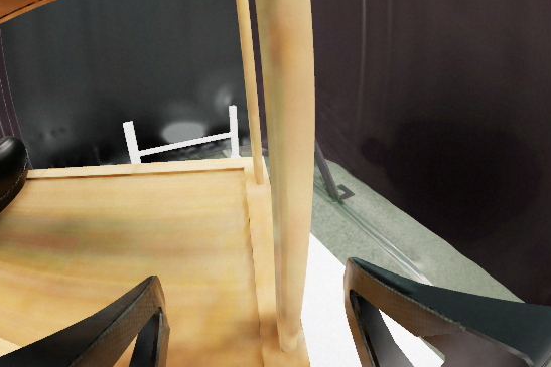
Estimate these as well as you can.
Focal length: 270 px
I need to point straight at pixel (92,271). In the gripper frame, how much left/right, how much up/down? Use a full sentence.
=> The alignment correction needed for pixel (92,271) in the tool frame is 9.6 cm to the left and 3.9 cm down.
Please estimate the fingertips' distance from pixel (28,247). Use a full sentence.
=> The gap between the jaw tips and pixel (28,247) is about 18.0 cm.
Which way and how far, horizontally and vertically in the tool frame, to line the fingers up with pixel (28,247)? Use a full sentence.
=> The alignment correction needed for pixel (28,247) in gripper coordinates is 16.4 cm to the left and 3.9 cm down.
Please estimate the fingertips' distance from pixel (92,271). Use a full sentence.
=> The gap between the jaw tips and pixel (92,271) is about 11.3 cm.
